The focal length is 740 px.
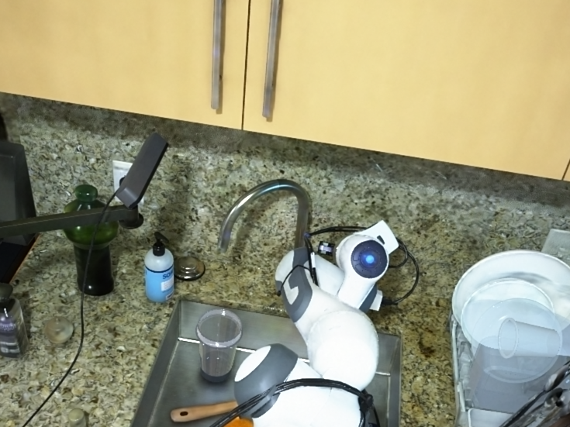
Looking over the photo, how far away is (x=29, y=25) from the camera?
1.138 meters

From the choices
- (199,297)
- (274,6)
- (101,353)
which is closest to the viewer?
(274,6)

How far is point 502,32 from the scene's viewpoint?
1032mm

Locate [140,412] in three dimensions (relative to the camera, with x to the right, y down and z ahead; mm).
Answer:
(-294, 406, 1517)

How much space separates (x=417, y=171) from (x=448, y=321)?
358mm

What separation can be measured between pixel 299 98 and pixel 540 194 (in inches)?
26.02

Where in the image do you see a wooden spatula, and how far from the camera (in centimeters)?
(205,412), 164.3 centimeters

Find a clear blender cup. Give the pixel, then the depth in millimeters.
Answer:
[221, 346], 1617 millimeters

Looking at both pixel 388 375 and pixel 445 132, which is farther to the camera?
pixel 388 375

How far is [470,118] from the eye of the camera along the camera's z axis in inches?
44.25

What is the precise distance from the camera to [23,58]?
46.30 inches

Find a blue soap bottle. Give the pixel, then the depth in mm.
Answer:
(159,288), 1650 mm

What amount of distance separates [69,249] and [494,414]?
1.036 metres

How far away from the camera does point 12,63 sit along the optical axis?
46.67 inches

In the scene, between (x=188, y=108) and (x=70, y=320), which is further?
(x=70, y=320)

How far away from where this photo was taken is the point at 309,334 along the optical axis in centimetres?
113.6

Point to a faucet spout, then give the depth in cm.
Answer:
(235, 211), 146.4 cm

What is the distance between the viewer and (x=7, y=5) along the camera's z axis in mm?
1122

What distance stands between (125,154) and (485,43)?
2.872ft

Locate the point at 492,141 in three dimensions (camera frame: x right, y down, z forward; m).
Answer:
(0.320, -0.112, 1.143)

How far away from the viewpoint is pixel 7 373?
1.501 metres
